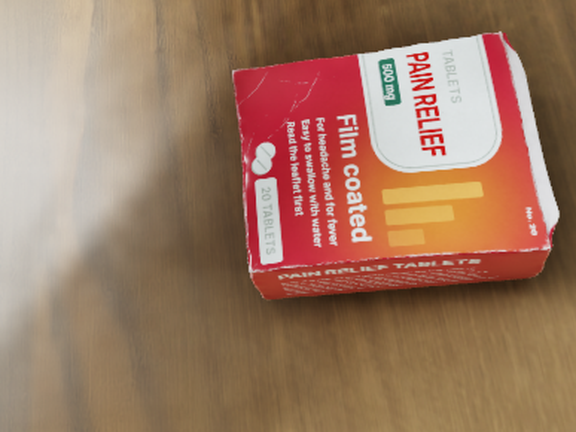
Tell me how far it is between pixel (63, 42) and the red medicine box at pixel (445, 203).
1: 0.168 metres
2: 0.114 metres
1: 0.168 metres
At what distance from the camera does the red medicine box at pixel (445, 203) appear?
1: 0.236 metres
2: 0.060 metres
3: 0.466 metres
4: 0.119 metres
1: 0.236 metres
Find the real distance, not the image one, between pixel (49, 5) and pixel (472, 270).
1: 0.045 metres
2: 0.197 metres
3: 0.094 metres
2: 0.197 metres
